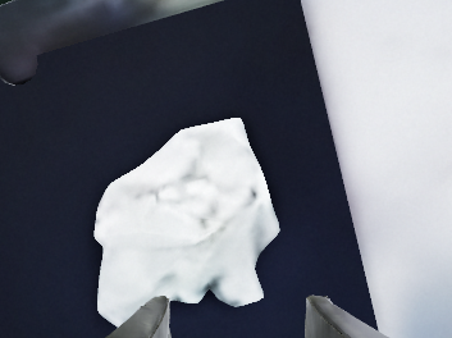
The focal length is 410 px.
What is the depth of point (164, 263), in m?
0.29
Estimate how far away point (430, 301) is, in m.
0.30
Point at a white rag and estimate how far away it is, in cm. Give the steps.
Pixel: (192, 209)
Edges: (94, 235), (272, 206)
Span in pixels = sqrt((272 - 94)**2 + (235 - 206)**2) = 180 px
Actual span ~ 12.2 cm
Distance from the camera = focal length * actual span / span in pixels = 410 * 12.2 / 180 = 27.8 cm
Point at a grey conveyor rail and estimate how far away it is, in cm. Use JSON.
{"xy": [22, 18], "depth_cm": 27.2}
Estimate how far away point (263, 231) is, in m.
0.28
